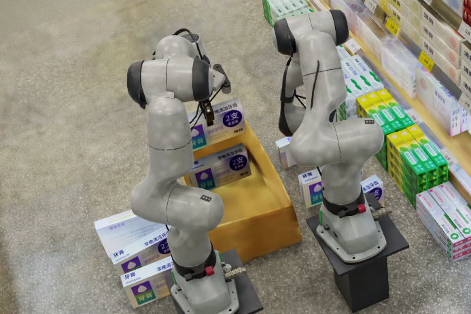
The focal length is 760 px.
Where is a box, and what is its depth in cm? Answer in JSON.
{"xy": [202, 174], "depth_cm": 281.8}
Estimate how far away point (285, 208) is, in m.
2.438
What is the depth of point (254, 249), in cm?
258.5
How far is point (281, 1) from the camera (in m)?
3.502
